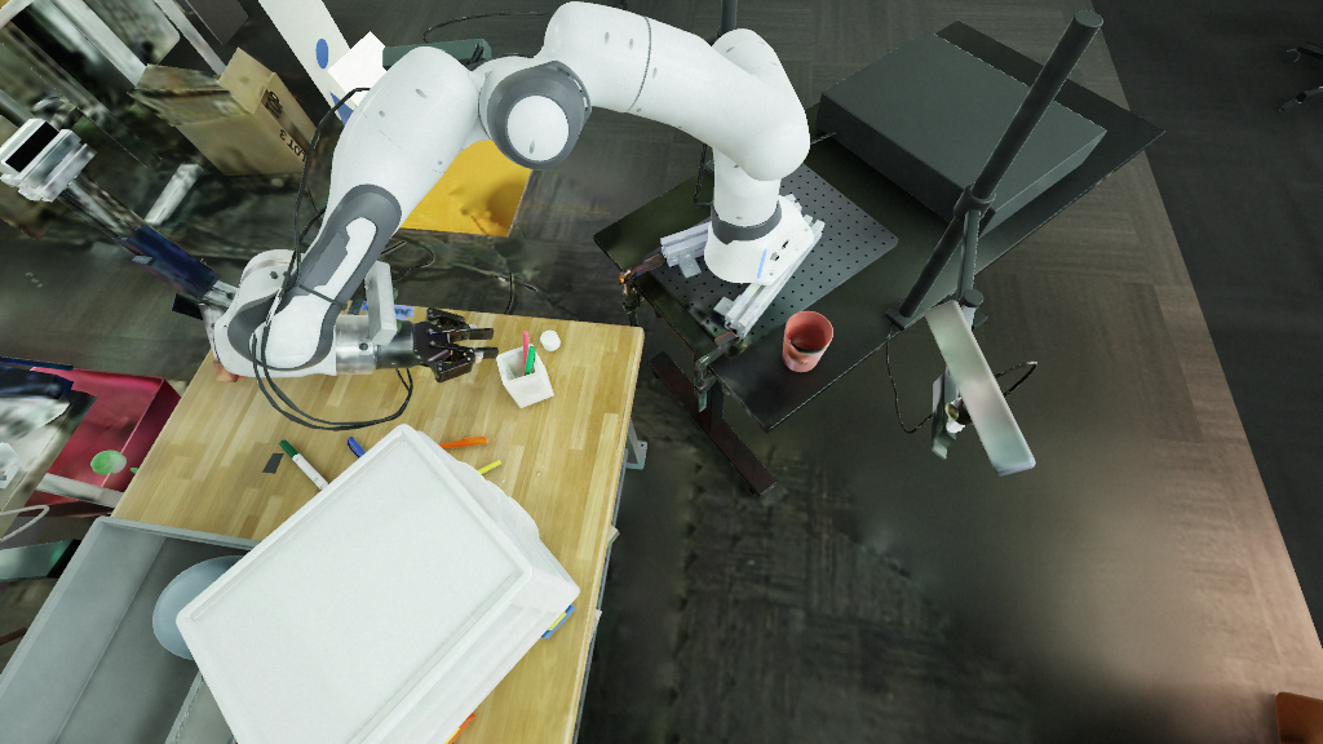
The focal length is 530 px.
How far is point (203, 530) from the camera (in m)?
0.94
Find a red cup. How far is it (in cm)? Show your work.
Location: (808, 342)
Edges: (808, 311), (808, 370)
Size in the image = 370 - 311 = 59 px
Physical size ≈ 11.0 cm
Distance = focal length * physical size / size in the image = 530 * 11.0 / 59 = 98.8 cm
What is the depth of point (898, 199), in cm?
118.4
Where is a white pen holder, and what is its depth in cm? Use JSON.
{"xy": [526, 390], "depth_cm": 96.7}
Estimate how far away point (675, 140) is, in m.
2.41
